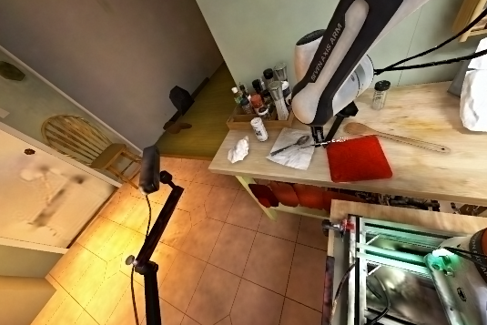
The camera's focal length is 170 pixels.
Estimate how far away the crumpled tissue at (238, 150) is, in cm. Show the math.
True span ~ 12.5 cm
Opposite edges: (230, 160), (248, 141)
Span in pixels = sqrt((248 - 230)**2 + (160 - 141)**2) = 26 px
Distance = focal length * true span / span in pixels = 170 * 12.5 / 26 = 81.7 cm
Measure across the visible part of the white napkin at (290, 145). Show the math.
True span ~ 18.7 cm
Opposite edges: (275, 140), (313, 153)
Span in pixels = sqrt((313 - 275)**2 + (153 - 140)**2) = 40 px
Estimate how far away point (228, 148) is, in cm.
88.1
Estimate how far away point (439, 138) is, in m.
0.567
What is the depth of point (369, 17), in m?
0.179
